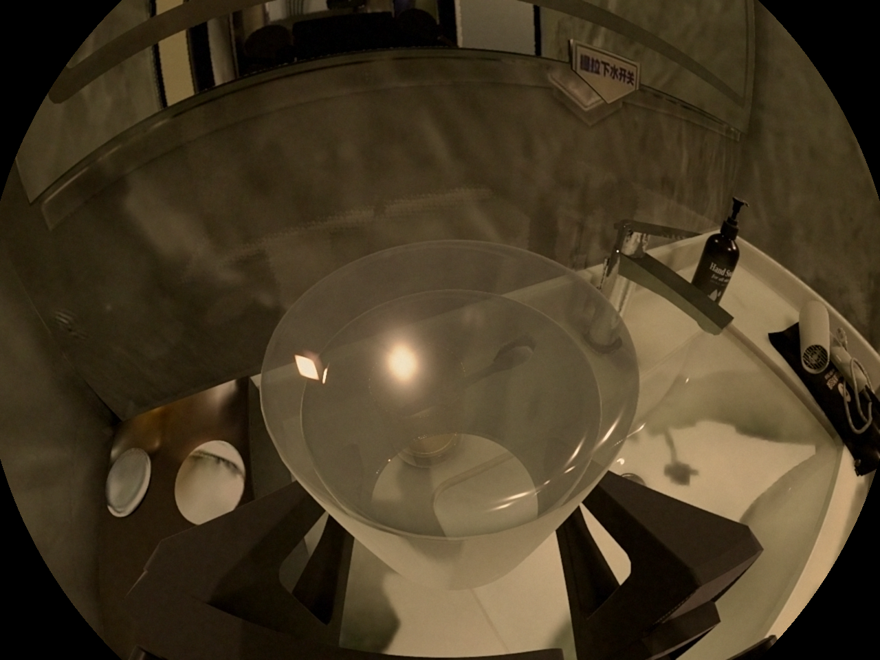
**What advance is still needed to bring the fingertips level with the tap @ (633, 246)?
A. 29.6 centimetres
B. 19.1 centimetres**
B. 19.1 centimetres

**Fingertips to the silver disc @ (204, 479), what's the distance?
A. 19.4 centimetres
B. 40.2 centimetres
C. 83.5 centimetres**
A. 19.4 centimetres

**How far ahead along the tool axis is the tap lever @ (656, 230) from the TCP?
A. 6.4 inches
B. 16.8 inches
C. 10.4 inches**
A. 6.4 inches

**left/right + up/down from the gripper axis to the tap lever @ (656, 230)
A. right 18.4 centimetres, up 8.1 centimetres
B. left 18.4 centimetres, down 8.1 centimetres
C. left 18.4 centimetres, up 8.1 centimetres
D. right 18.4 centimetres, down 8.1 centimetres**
A. right 18.4 centimetres, up 8.1 centimetres

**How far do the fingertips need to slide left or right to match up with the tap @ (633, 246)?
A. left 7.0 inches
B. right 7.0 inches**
B. right 7.0 inches

